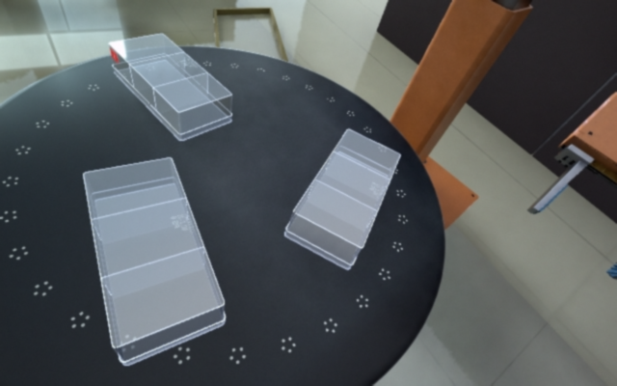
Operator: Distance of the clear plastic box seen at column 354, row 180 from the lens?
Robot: about 462 mm
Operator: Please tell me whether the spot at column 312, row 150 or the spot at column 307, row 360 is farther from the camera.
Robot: the spot at column 312, row 150
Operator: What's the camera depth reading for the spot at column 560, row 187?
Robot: about 359 mm
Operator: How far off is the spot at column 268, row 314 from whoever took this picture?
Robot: about 370 mm
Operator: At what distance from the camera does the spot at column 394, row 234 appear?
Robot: about 487 mm
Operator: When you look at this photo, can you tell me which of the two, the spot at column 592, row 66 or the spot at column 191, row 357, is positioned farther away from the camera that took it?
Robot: the spot at column 592, row 66
